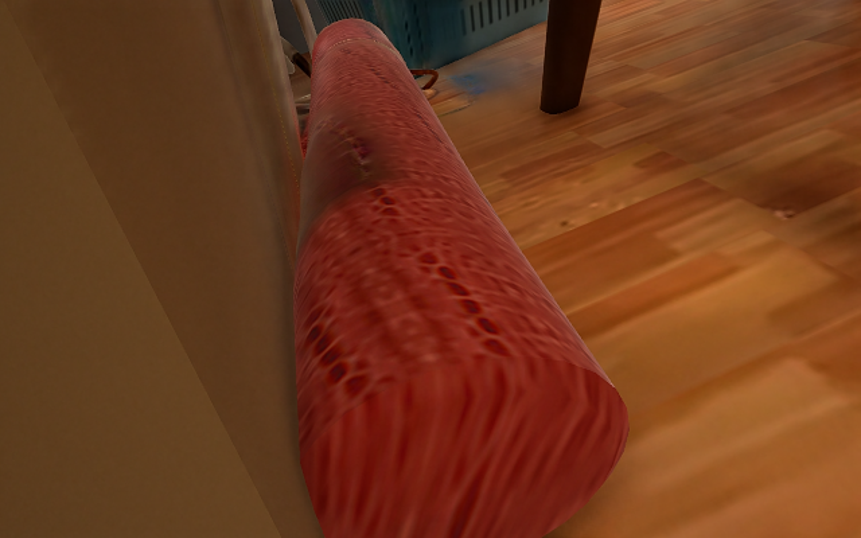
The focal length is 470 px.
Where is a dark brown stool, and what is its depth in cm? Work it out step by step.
Position in the image: (572, 41)
Edge pixels: (544, 54), (589, 58)
Span in the image = sqrt((589 - 544)**2 + (58 - 54)**2) = 45 px
Actual span ~ 3.4 cm
Distance from the camera = focal length * actual span / span in the image = 470 * 3.4 / 45 = 35.5 cm
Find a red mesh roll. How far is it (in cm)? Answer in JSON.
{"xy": [415, 276], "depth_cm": 12.5}
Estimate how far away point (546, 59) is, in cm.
38.3
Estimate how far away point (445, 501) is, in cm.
12.0
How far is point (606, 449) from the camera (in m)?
0.12
